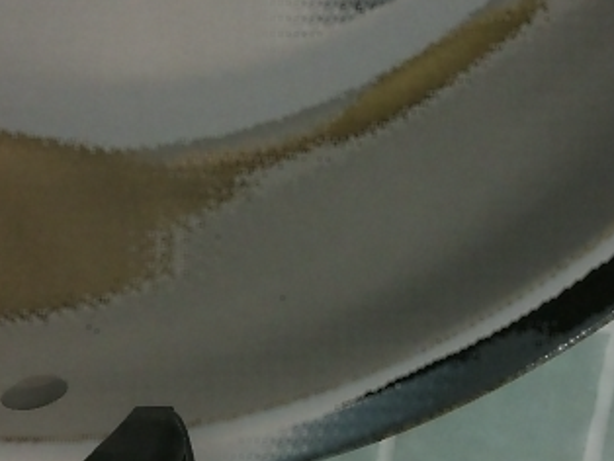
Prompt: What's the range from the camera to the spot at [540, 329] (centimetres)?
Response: 13.7

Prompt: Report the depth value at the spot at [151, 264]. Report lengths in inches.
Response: 7.7

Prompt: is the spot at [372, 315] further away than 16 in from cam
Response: no

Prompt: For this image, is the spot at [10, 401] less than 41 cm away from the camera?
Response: yes

